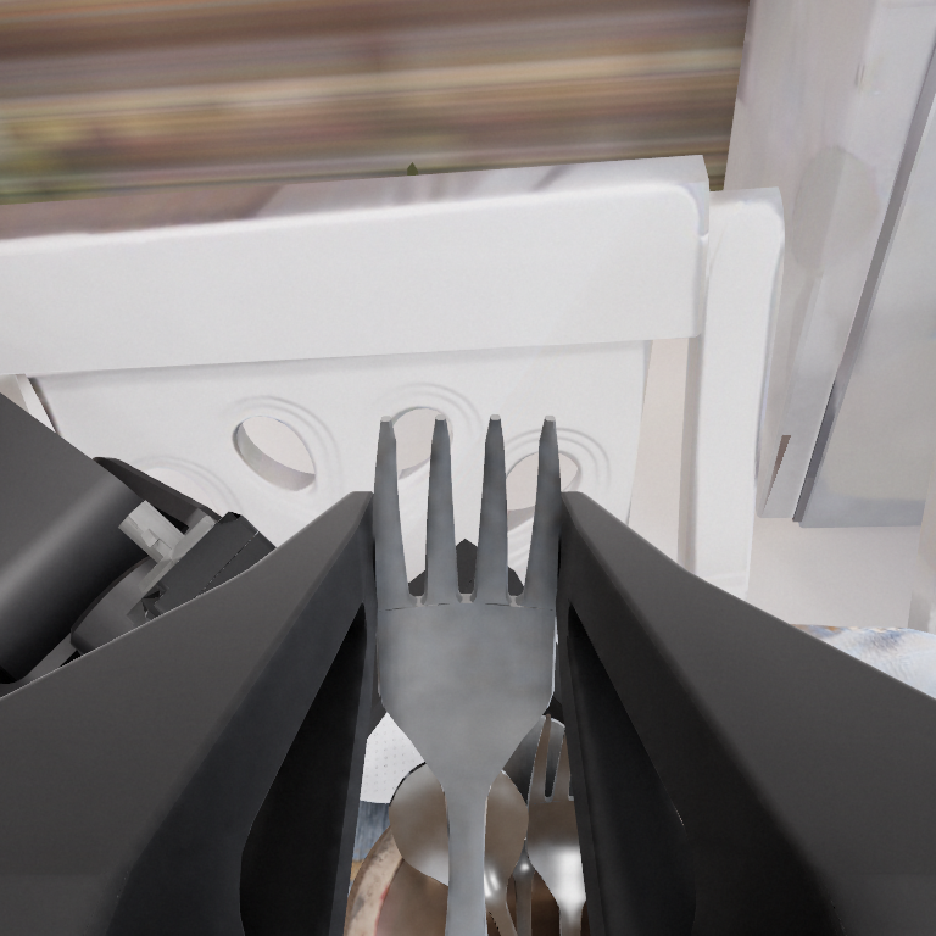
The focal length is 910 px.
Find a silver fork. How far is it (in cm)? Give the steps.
Location: (438, 644)
Edge pixels: (378, 675), (554, 675)
Span in pixels = 554 - 378 = 176 px
Actual span ~ 2.4 cm
Distance = focal length * actual span / span in pixels = 910 * 2.4 / 176 = 12.4 cm
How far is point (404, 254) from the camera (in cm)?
35.4
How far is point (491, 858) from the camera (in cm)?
24.2
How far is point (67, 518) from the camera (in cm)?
25.5
